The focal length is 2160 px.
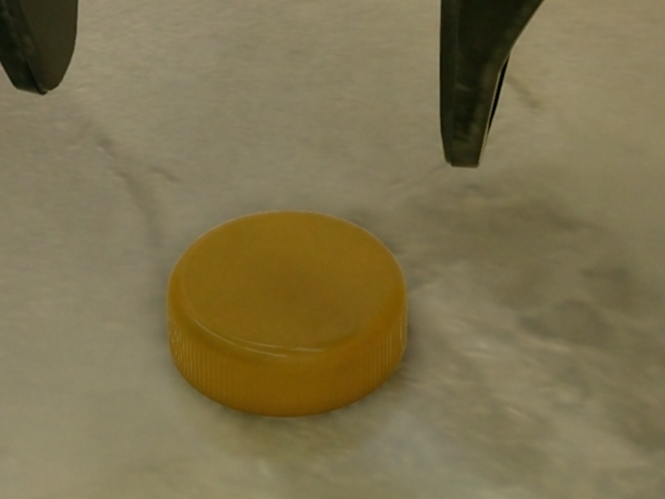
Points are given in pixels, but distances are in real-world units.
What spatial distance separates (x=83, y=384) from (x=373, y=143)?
8.2cm

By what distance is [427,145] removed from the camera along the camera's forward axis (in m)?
0.408

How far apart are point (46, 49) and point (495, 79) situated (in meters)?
0.072

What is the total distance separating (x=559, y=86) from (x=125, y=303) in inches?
4.04

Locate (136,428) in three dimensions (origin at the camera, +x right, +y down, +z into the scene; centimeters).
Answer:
(-3.2, 2.9, 34.9)

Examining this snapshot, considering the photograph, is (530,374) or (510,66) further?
(510,66)

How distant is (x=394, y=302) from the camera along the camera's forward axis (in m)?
0.354

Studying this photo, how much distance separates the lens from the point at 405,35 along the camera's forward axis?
17.17 inches

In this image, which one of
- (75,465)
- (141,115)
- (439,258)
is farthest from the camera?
(141,115)

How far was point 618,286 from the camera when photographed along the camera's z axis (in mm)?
376

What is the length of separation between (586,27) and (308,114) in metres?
0.064

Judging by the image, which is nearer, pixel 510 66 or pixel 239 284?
pixel 239 284

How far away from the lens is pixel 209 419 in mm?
350

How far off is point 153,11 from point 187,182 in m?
0.058

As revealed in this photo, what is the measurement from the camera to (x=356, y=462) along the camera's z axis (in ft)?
1.125

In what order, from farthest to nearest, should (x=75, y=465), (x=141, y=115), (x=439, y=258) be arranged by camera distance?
(x=141, y=115) > (x=439, y=258) > (x=75, y=465)

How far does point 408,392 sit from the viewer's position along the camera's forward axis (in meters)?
0.355

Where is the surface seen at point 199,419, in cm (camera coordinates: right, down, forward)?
(-2.1, 2.8, 35.0)

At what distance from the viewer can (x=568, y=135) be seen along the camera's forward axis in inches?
16.14

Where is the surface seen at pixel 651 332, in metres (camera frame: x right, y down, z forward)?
(0.054, 0.014, 0.367)

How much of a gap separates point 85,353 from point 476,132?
86 mm

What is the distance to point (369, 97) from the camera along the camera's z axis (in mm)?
420

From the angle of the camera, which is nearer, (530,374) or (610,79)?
(530,374)
